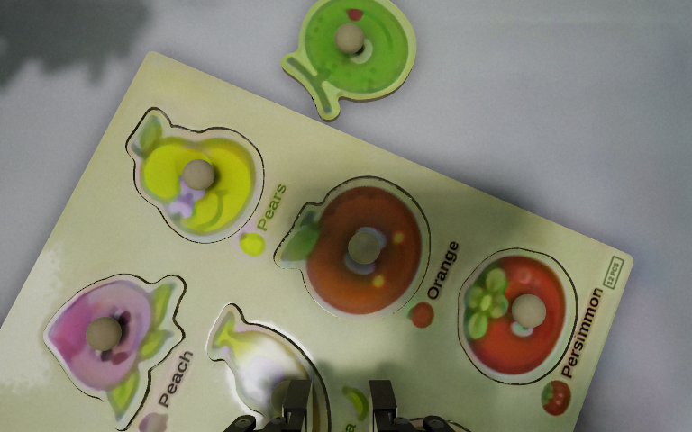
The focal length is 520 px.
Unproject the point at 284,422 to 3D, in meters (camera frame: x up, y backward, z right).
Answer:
(-0.061, -0.152, -0.018)

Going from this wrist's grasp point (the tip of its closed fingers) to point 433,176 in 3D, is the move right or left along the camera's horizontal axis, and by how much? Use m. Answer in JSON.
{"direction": "right", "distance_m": 0.039}

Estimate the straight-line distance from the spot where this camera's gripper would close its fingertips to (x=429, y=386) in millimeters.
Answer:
44

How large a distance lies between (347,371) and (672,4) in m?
0.22

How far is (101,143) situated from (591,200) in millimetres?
211

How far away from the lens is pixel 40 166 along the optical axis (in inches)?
8.86

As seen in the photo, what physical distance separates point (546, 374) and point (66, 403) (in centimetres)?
19.0

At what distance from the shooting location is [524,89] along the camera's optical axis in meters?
0.23

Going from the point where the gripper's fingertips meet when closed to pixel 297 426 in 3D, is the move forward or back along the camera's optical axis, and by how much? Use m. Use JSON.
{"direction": "back", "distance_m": 0.029}

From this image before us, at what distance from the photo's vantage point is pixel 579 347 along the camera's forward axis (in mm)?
206

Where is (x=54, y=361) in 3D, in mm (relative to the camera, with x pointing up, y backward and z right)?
(-58, -205, -116)

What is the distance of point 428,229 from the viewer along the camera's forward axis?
0.22 m

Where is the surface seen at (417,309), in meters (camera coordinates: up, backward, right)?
(-0.038, -0.208, 0.029)

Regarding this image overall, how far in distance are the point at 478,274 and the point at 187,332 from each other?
0.392 feet

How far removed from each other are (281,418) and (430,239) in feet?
0.32

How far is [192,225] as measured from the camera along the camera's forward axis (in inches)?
8.39

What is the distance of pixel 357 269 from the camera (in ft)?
0.69

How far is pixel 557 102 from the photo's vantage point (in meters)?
0.23

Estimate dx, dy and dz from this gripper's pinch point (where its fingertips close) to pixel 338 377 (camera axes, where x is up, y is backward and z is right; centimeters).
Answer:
(0.2, -2.7, -0.1)

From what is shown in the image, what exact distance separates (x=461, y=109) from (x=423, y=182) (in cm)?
4.1

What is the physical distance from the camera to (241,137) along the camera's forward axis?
0.719ft

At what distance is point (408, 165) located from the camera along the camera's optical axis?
21.7cm
